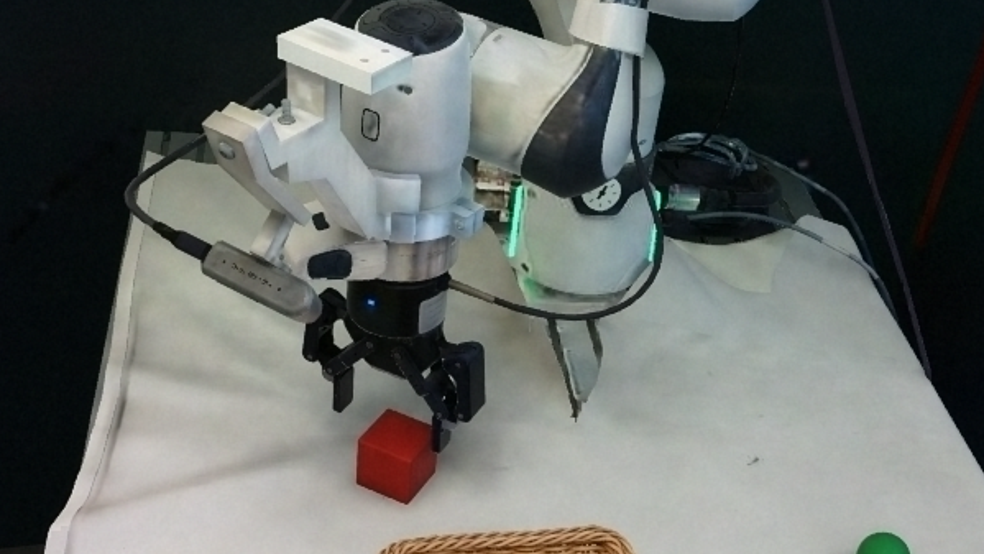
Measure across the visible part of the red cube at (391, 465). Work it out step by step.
Actual size ≈ 6.9 cm
Endpoints: (380, 494), (412, 417)
Apparent size = √((412 - 380)² + (494 - 417)²) = 83 px
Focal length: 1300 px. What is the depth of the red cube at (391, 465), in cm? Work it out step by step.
Depth = focal length × actual size / apparent size = 1300 × 6.9 / 83 = 108.1 cm
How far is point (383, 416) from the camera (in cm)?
107.5
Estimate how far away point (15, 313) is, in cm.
165.3
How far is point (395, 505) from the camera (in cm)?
106.6
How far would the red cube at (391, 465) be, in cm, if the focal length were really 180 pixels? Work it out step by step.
Depth = focal length × actual size / apparent size = 180 × 6.9 / 83 = 15.0 cm
